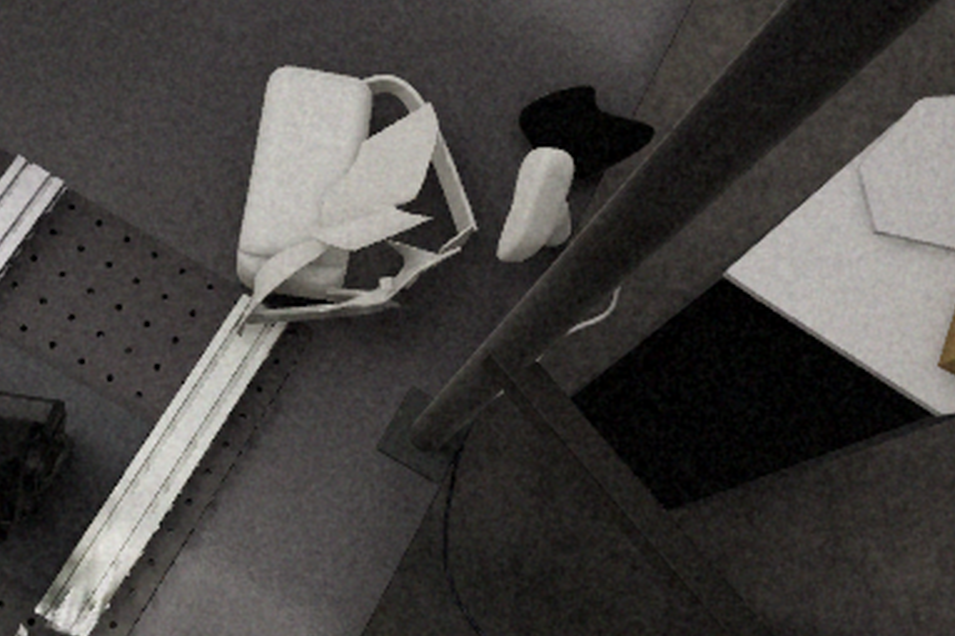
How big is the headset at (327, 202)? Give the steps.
Actual span ~ 18.3 cm
Endpoints: (246, 202), (468, 202)
Apparent span = 468 - 246 = 222 px
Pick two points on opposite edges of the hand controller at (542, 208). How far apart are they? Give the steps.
Actual span ~ 9.0 cm
Endpoints: (528, 259), (559, 149)
Apparent span = sqrt((559 - 528)**2 + (259 - 149)**2) = 114 px
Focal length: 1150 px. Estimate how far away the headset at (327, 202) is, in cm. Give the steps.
Depth = focal length * actual span / apparent span = 1150 * 18.3 / 222 = 94.8 cm
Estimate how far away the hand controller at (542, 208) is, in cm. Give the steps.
Depth = focal length * actual span / apparent span = 1150 * 9.0 / 114 = 90.8 cm
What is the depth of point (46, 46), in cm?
94.3
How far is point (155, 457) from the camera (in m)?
0.840
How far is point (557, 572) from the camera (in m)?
1.744
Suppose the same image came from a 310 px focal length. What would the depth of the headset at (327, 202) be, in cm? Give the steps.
Depth = focal length * actual span / apparent span = 310 * 18.3 / 222 = 25.6 cm
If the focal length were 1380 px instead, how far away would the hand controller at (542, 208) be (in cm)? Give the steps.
Depth = focal length * actual span / apparent span = 1380 * 9.0 / 114 = 108.9 cm
